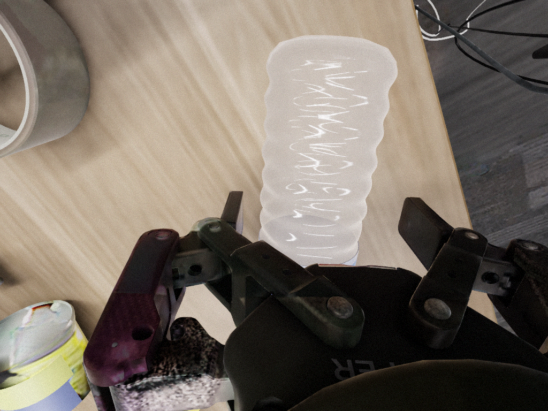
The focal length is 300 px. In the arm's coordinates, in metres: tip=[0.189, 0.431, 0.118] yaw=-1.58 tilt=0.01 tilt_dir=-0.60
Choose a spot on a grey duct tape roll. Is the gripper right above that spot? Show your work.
Grey duct tape roll: at (64, 81)
Going straight down, the gripper lands at: (314, 180)
Gap right in the image: about -0.138 m
Gap up in the image: about 0.058 m
Image right, in the arm's axes = (cos(yaw), sin(yaw)) = (cos(-1.58), sin(-1.58)) = (-0.009, -1.000)
Image up, in the arm's axes = (-sin(yaw), cos(yaw)) = (1.000, -0.009)
Move = gap right * image right + gap up * image up = -0.138 * (-0.009, -1.000) + 0.058 * (1.000, -0.009) = (0.059, 0.137) m
New position = tip + move = (0.189, 0.431) + (0.059, 0.137) = (0.248, 0.568) m
Distance to move = sqrt(0.059^2 + 0.137^2) = 0.149 m
Lined up (within 0.02 m)? 0.149 >= 0.02, so no
